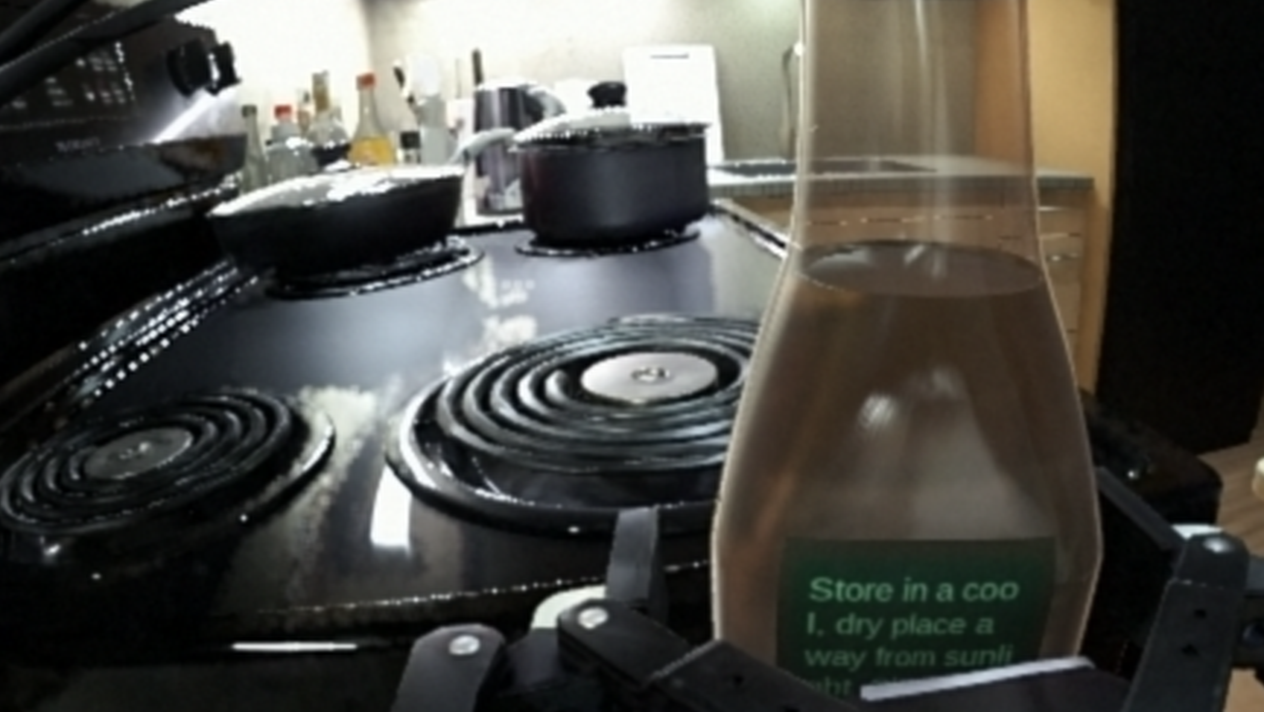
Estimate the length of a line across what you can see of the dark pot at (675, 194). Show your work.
True size ≈ 17.6 cm
Edge pixels: (520, 195), (709, 181)
Size in the image = √((709 − 520)² + (195 − 181)²) = 190 px
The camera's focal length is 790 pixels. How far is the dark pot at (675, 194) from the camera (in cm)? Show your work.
Distance = focal length × true size ÷ size in the image = 790 × 17.6 ÷ 190 = 73.2 cm
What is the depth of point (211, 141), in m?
0.67
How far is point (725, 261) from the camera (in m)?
0.62
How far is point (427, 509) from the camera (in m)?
0.26
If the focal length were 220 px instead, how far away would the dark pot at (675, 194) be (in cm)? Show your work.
Distance = focal length × true size ÷ size in the image = 220 × 17.6 ÷ 190 = 20.4 cm
